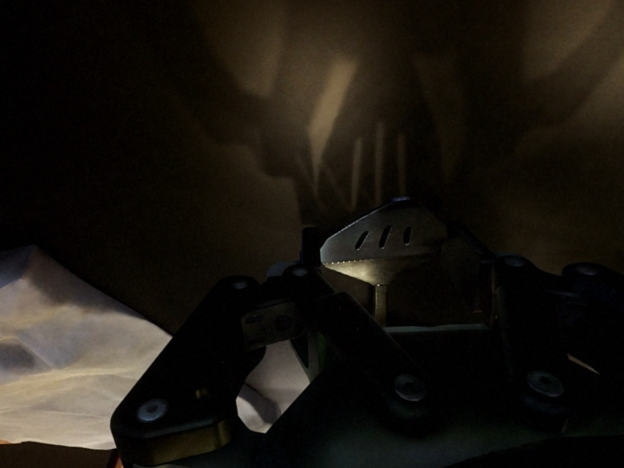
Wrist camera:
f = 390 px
Camera-wise, the spot at pixel column 426, row 338 or the pie server at column 421, row 247, which is closer?
Answer:
the spot at pixel column 426, row 338
Camera-wise, the spot at pixel column 192, row 308 or the spot at pixel column 4, row 42, which is closer?
Answer:
the spot at pixel column 4, row 42
Camera-wise, the spot at pixel column 11, row 324 or the spot at pixel column 375, row 49, which is closer?
Answer:
the spot at pixel column 375, row 49
Can you measure the spot at pixel column 11, row 324 to the pie server at column 421, row 247? A rough figure will do.
Answer:
0.20 m
